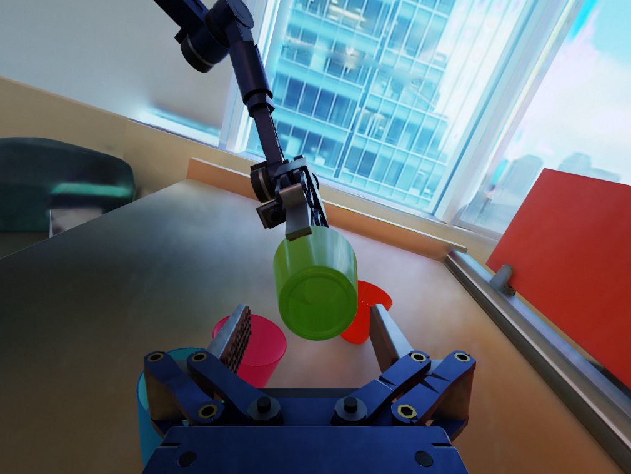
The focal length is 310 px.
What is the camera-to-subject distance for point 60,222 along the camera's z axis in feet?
5.12

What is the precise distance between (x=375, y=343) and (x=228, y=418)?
3.75 inches

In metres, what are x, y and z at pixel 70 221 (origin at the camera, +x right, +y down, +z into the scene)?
(-1.283, -0.080, 1.600)

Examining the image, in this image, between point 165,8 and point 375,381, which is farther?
point 165,8

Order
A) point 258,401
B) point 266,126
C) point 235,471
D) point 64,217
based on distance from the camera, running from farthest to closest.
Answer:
point 64,217, point 266,126, point 258,401, point 235,471

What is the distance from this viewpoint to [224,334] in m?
0.15

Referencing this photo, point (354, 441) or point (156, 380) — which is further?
point (156, 380)

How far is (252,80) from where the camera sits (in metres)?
0.57

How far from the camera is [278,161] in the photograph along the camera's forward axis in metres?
0.55

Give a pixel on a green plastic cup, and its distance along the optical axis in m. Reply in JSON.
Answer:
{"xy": [314, 311], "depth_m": 0.203}

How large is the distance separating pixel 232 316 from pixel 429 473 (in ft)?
0.41

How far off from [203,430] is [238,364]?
0.07m

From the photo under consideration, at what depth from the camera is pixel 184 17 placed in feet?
1.98

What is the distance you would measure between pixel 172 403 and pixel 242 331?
5.0 cm

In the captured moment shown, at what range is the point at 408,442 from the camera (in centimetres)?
8.4

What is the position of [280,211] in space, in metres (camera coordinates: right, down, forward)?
(-0.040, -0.029, 0.349)

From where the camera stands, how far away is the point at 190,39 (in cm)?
64.0

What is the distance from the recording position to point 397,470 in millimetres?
76
